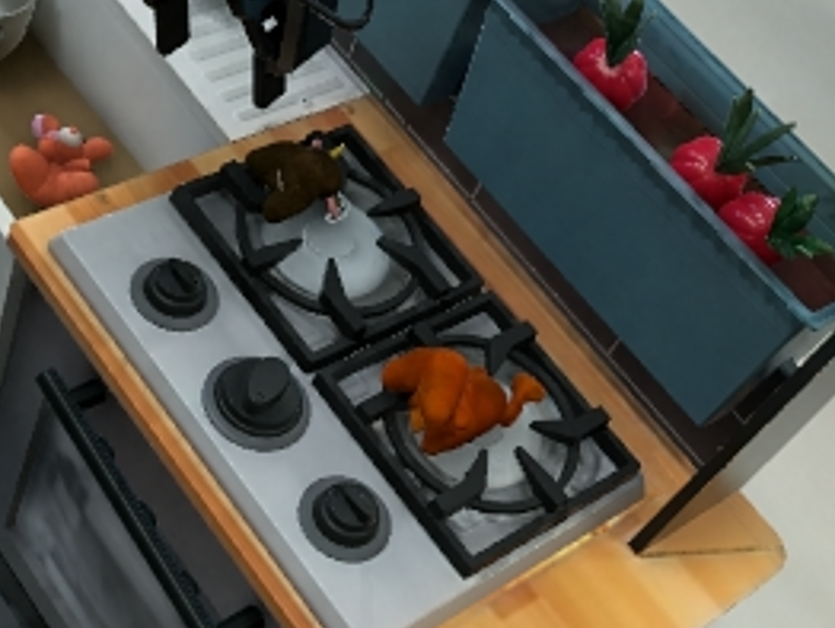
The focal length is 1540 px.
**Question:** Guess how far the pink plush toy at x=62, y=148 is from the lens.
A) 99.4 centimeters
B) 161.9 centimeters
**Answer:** A

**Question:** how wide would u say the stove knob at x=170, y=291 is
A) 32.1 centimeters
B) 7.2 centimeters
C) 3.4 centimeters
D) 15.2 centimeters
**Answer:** C

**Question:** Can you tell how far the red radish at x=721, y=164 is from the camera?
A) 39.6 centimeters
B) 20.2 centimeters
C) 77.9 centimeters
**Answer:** C

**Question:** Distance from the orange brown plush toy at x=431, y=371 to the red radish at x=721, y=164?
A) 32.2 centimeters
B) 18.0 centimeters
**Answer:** B

